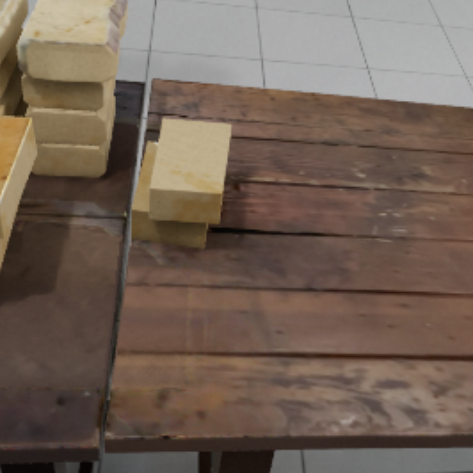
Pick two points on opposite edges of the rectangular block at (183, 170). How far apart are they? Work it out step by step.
Physical span ≈ 8.0 cm
Endpoints: (153, 167), (223, 176)
Span in the image = √((223 - 153)² + (176 - 167)²) = 71 px
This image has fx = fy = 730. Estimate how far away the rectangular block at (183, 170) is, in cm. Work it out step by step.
Depth = focal length · physical span / span in the image = 730 · 8.0 / 71 = 82.3 cm
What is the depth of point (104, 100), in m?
0.883
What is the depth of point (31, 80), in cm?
85.0
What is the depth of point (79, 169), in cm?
93.1
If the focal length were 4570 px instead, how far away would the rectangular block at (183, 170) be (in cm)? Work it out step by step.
Depth = focal length · physical span / span in the image = 4570 · 8.0 / 71 = 514.9 cm
